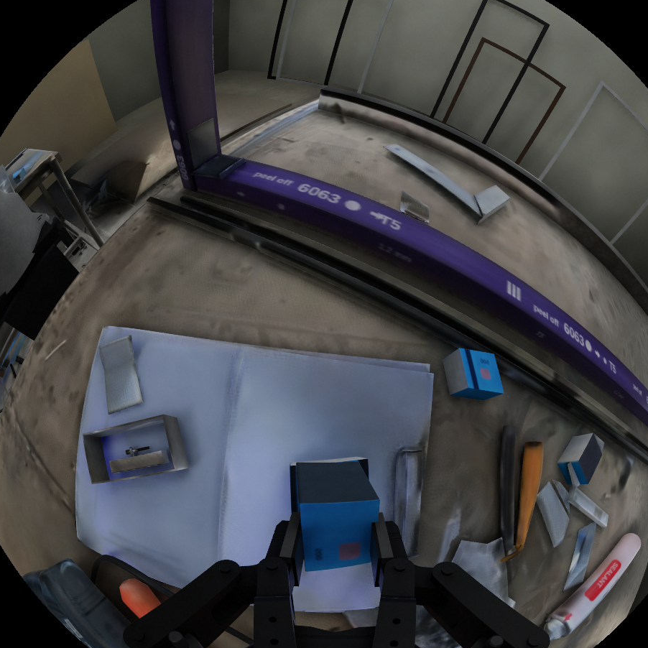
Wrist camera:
Estimate depth: the black rail at (554, 385).
[a] 101 millimeters
[b] 65 millimeters
[c] 157 millimeters
[d] 243 millimeters
[d]
Compute the norm of the vector from the purple profile at (421, 253) to the spot at (430, 261).
13 millimeters
The orange black cutter at (533, 454) — depth?
[a] 194 millimeters
[b] 436 millimeters
[c] 291 millimeters
[d] 129 millimeters
[a]
